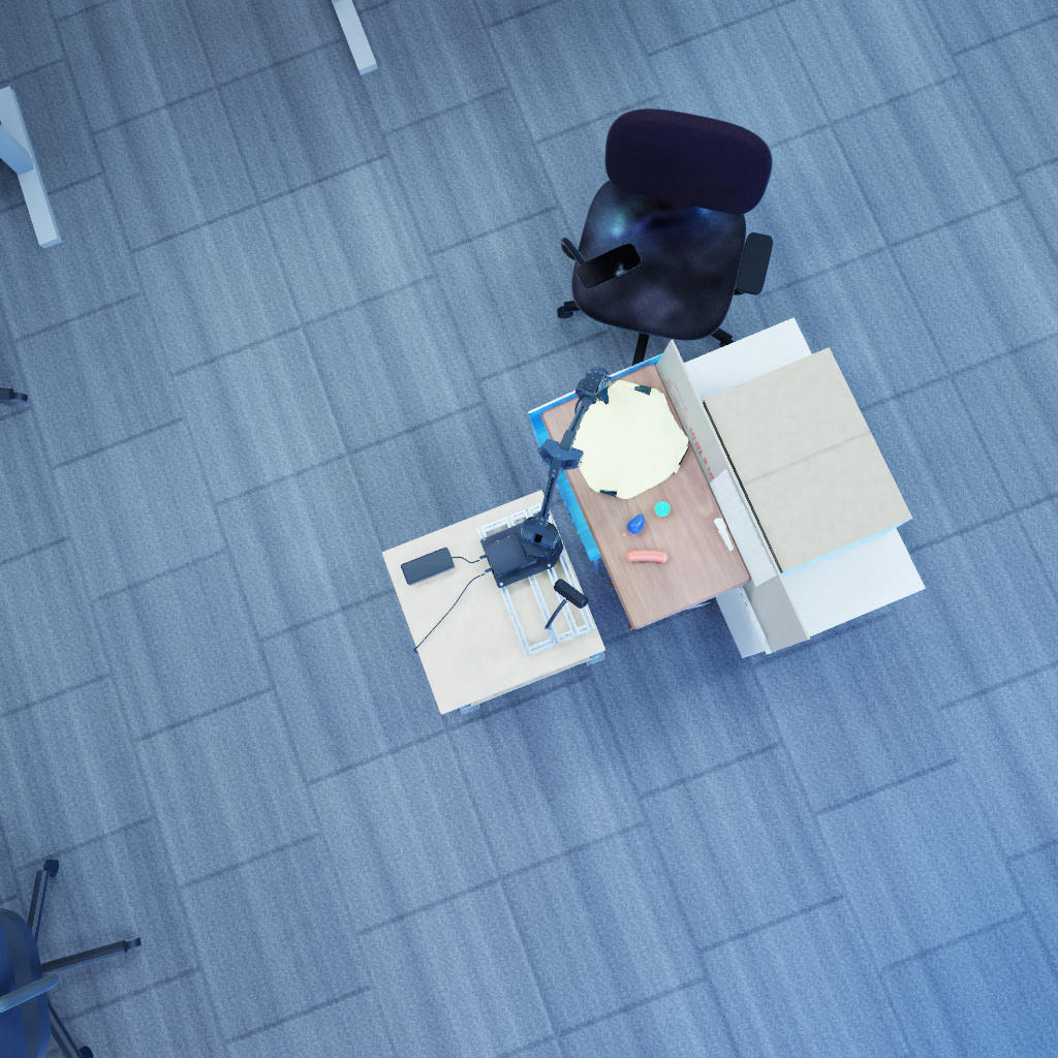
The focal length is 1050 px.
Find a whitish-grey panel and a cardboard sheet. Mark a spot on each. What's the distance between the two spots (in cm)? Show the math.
Whitish-grey panel: at (726, 493), depth ≈ 279.2 cm
Cardboard sheet: at (708, 448), depth ≈ 281.6 cm
Offset across the image ≈ 12.8 cm
Depth offset = 281.6 - 279.2 = 2.4 cm
Distance = √(offset across the image² + depth offset²) = √(12.8² + 2.4²) = 13.0 cm
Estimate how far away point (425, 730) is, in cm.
346.1
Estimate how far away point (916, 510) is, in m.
3.491
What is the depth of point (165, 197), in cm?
383.6
